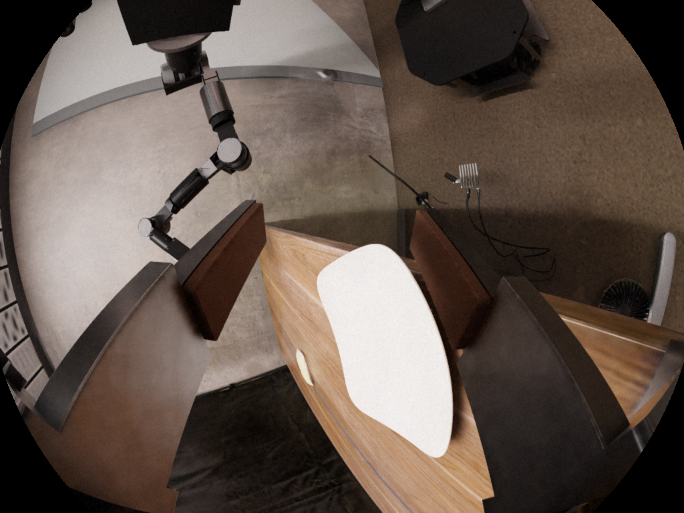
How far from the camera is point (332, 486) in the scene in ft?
1.707

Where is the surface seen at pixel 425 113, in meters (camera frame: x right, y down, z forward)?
(0.440, -0.749, 1.095)

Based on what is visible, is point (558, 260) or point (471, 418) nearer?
point (471, 418)

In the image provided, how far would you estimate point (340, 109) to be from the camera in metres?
1.224

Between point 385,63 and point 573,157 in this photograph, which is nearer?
point 573,157

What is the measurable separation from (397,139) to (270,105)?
753mm

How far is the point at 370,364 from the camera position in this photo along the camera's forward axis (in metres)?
0.280

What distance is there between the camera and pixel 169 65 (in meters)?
0.451

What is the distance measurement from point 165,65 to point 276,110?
2.204ft

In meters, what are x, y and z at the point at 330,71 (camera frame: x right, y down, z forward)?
(-0.067, -1.059, 1.139)

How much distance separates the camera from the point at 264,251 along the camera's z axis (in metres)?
0.955

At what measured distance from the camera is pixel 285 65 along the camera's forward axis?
3.374ft

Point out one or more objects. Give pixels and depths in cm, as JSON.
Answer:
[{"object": "white plate", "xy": [390, 306], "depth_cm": 21.5}]

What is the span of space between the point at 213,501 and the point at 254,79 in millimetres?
1789

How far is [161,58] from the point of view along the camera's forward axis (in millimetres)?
720

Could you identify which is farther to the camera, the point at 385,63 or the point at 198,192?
the point at 385,63

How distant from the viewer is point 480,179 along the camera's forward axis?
933 millimetres

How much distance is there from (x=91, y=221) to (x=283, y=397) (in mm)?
1275
